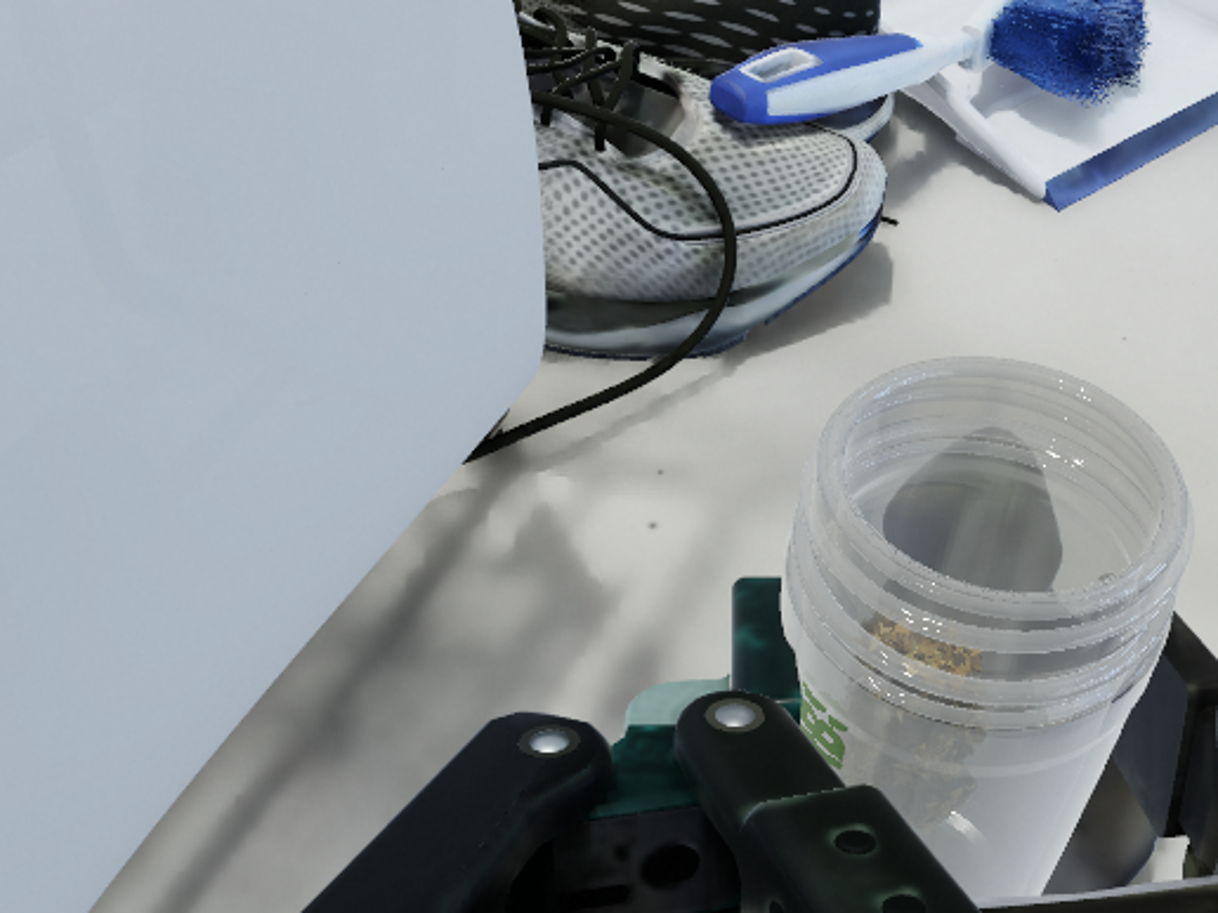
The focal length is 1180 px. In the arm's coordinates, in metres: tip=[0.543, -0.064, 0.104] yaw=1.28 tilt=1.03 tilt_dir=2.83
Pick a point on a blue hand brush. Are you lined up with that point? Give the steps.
Blue hand brush: pixel (1068, 34)
Going straight down, the gripper lands at: (927, 657)
Offset right in the image ≈ 0.122 m
Offset up in the image ≈ 0.348 m
Image right, in the arm's axes = (cos(yaw), sin(yaw)) = (cos(1.28), sin(1.28)) = (0.287, 0.958)
Image up, in the arm's axes = (-sin(yaw), cos(yaw)) = (-0.958, 0.287)
Move = offset right · image right + offset up · image up = 0.122 · (0.287, 0.958) + 0.348 · (-0.958, 0.287) = (-0.298, 0.217) m
Target = tip + move = (0.543, -0.064) + (-0.298, 0.217) = (0.245, 0.153) m
Distance to move = √((-0.298)² + 0.217²) = 0.369 m
Lined up (within 0.02 m)? 0.369 ≥ 0.02, so no
